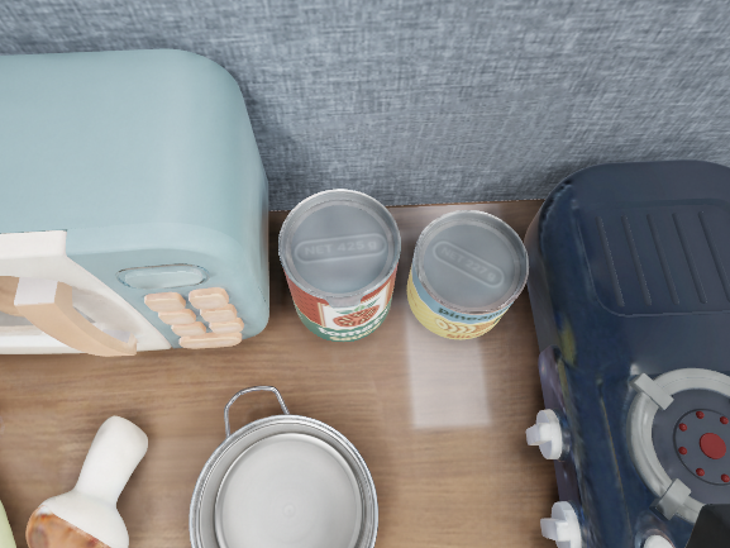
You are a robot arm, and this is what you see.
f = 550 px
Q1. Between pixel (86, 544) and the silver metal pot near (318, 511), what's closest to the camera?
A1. pixel (86, 544)

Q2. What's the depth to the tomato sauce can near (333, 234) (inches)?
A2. 12.0

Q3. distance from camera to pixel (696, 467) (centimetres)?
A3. 29.0

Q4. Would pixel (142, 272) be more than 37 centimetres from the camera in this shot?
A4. No.

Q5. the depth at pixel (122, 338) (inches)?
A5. 12.4

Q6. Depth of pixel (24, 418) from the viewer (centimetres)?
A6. 33.8

